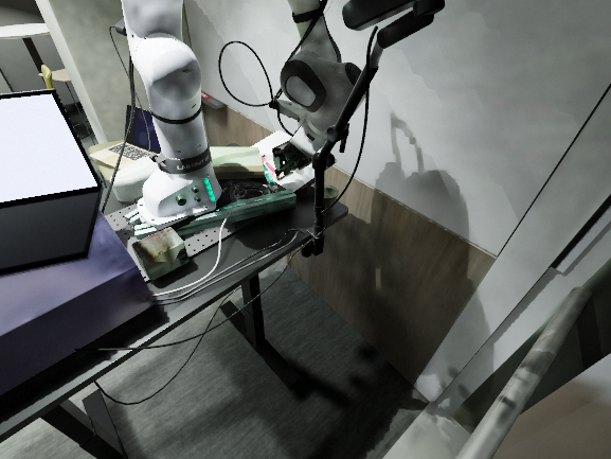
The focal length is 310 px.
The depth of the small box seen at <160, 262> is 25.5in.
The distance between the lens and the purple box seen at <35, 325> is 18.0in.
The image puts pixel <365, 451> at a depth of 51.5in.
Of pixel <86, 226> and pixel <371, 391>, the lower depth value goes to pixel <86, 226>.
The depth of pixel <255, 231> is 32.2in.
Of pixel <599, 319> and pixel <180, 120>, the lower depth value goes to pixel <180, 120>.
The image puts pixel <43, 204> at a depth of 25.0in.
